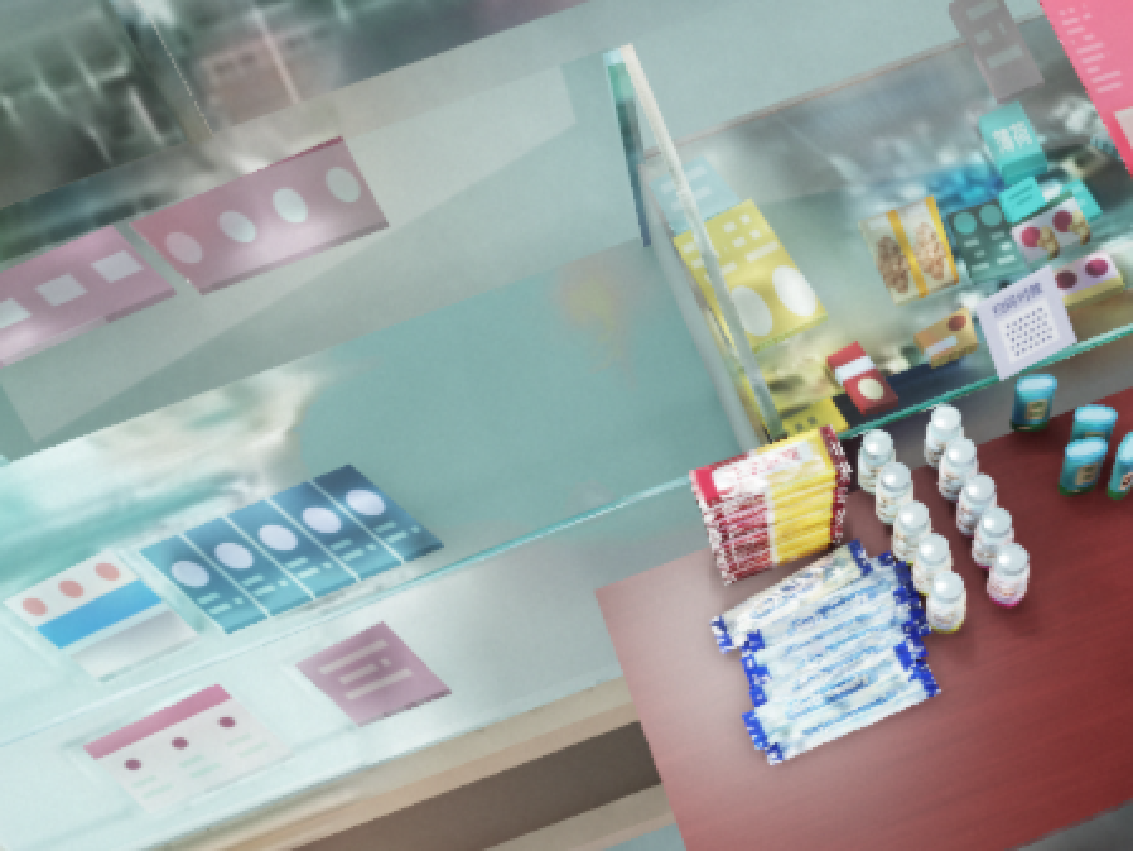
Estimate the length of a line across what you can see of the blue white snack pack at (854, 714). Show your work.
Physical size: about 18.1 cm
Endpoints: (767, 758), (933, 675)
Size in the image = sqrt((933 - 767)^2 + (758 - 675)^2) = 186 px
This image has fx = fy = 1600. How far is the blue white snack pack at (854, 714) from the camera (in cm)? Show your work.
Depth = focal length * physical size / size in the image = 1600 * 18.1 / 186 = 155.7 cm
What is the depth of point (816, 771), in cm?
152.8
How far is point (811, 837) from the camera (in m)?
1.501
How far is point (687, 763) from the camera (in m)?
1.546
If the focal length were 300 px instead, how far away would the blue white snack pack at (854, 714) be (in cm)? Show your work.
Depth = focal length * physical size / size in the image = 300 * 18.1 / 186 = 29.2 cm
